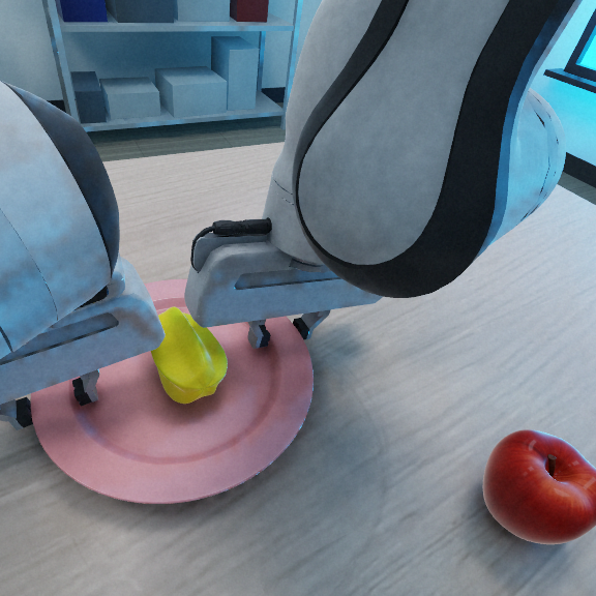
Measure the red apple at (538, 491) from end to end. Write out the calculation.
Real size ~ 7.6 cm
Edges: (504, 528), (578, 451)
Size in the image = sqrt((578 - 504)**2 + (528 - 451)**2) = 107 px
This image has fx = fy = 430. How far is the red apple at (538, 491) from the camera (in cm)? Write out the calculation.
Depth = focal length * real size / size in the image = 430 * 7.6 / 107 = 30.5 cm
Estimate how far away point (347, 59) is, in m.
0.25
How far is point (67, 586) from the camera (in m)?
0.28
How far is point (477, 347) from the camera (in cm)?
47.3
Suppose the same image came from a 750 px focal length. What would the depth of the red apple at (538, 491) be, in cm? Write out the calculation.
Depth = focal length * real size / size in the image = 750 * 7.6 / 107 = 53.3 cm
